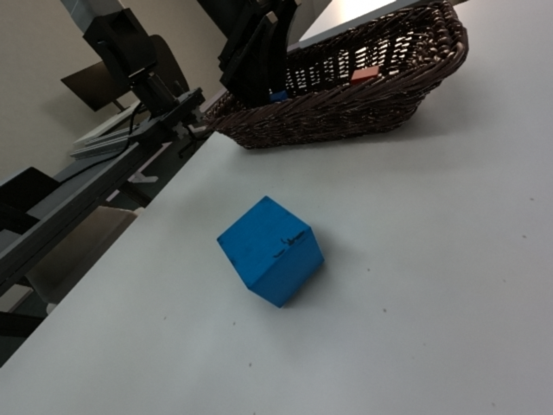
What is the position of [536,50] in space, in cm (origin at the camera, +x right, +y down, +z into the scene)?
(29.4, -17.7, 20.3)

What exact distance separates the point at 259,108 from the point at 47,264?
0.801 m

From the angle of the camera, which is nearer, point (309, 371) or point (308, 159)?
point (309, 371)

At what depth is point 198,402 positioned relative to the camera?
116 mm

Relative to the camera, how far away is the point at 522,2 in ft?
0.924

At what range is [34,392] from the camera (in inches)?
6.47

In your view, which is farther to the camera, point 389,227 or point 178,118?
point 178,118

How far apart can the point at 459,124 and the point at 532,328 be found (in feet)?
0.585

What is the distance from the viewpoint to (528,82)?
17.9cm

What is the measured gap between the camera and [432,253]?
119 mm

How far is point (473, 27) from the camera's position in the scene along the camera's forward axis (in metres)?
0.288

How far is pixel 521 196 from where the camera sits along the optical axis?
0.121 metres

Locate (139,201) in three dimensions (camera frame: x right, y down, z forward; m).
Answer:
(-0.400, -0.016, 0.525)

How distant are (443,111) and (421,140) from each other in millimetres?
54

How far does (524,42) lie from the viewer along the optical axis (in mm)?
219

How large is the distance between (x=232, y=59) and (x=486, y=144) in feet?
0.894

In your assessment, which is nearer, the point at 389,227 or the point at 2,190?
the point at 389,227
